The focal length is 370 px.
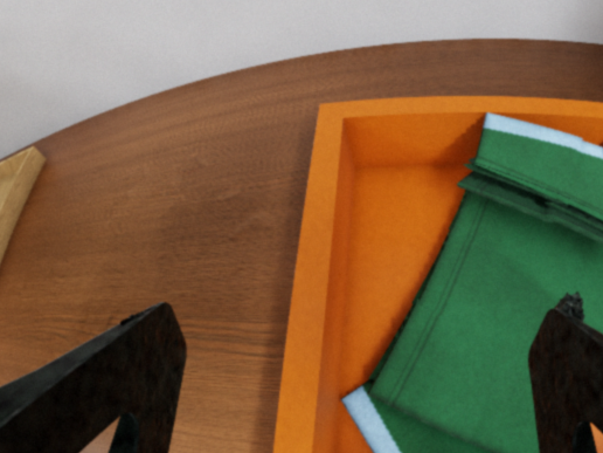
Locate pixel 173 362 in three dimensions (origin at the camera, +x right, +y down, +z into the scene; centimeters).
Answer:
(-2.8, 2.9, 7.3)

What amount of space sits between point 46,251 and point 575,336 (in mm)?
558

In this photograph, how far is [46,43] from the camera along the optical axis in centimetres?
45.0

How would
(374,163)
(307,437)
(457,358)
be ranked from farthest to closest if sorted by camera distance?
(374,163) → (457,358) → (307,437)

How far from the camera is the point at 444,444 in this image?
0.202m

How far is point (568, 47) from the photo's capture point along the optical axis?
387mm

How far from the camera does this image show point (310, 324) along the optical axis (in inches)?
8.30

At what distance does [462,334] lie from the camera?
23.0cm

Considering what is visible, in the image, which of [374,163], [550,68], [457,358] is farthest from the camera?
[550,68]

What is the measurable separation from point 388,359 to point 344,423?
0.056 m

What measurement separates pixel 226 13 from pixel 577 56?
1.596ft

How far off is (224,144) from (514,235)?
32.7 centimetres

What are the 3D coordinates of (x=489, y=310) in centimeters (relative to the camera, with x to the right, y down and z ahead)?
(13.3, 5.9, 23.4)

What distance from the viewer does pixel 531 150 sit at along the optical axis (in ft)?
0.772

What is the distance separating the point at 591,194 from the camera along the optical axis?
8.17 inches

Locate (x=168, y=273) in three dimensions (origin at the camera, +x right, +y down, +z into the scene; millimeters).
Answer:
(-132, 45, 350)

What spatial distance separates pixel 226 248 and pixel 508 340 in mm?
256

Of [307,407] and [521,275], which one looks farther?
[521,275]

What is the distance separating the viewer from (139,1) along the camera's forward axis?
412mm

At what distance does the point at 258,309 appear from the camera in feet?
0.995

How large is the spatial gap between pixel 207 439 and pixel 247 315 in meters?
0.110

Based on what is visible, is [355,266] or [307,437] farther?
[355,266]
